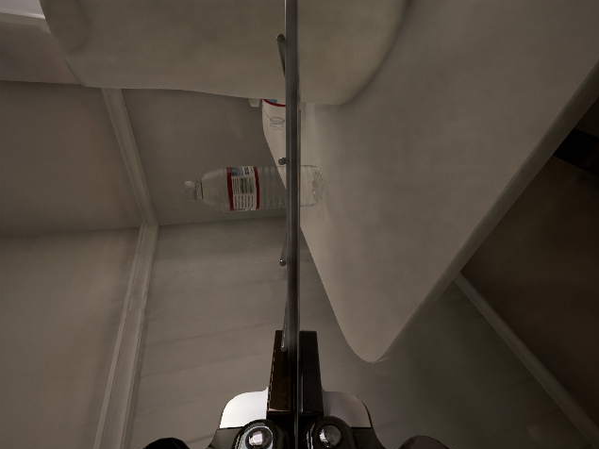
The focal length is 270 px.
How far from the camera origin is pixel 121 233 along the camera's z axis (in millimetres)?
1077

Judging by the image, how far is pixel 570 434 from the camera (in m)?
0.73

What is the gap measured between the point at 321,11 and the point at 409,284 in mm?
238

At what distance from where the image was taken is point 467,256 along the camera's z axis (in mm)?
189

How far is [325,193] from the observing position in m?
0.40

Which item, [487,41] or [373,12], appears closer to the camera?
[487,41]

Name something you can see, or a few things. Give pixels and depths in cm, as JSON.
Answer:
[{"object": "oven wire rack", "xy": [290, 51], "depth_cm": 6.5}, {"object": "water bottle", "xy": [225, 184], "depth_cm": 36.3}]

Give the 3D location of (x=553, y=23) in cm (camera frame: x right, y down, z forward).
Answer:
(11.5, -9.1, 12.4)

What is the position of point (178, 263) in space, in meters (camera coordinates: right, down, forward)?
(-0.444, 0.145, 1.000)

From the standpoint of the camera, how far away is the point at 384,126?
0.828ft

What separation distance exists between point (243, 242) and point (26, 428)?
743 mm

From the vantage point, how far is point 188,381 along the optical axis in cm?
71.6

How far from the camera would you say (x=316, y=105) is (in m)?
0.41

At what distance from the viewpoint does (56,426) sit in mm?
616

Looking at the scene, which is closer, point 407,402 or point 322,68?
point 322,68

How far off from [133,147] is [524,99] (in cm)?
104.4

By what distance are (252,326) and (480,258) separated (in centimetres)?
84.2

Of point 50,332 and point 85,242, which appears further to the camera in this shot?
point 85,242
